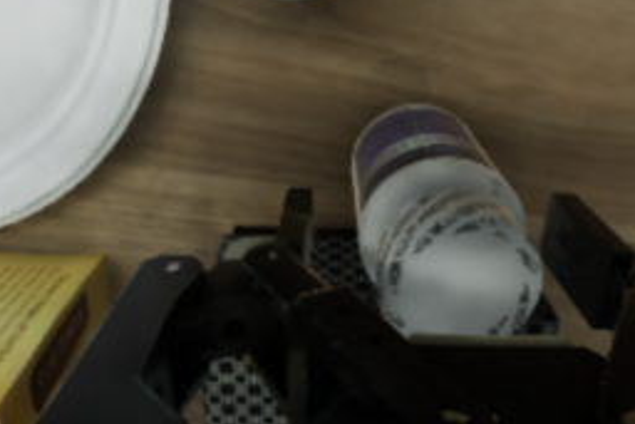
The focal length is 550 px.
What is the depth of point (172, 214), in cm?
21.5
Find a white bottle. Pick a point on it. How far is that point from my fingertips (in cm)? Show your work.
Where the fingertips would meet: pixel (425, 208), depth ≈ 17.1 cm
White bottle: pixel (403, 152), depth ≈ 15.7 cm
Forward = object depth - fingertip depth = 15.7 - 17.1 = -1.4 cm
Right of the fingertips ≈ -0.8 cm
Down from the fingertips ≈ -1.6 cm
Total distance = √(forward² + right² + down²) = √((-1.4)² + (-0.8)² + (-1.6)²) = 2.3 cm
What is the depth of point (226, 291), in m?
0.11
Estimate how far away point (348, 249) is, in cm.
19.9
